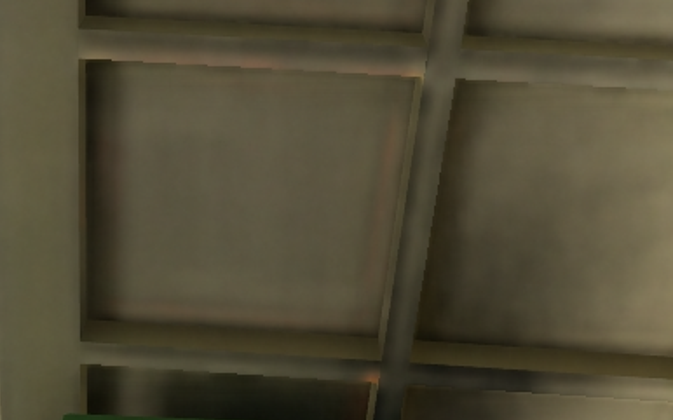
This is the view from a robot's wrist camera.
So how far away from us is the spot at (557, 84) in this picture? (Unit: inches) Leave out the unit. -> 3.3
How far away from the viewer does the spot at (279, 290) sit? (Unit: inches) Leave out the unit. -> 3.6
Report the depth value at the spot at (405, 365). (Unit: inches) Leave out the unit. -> 3.6
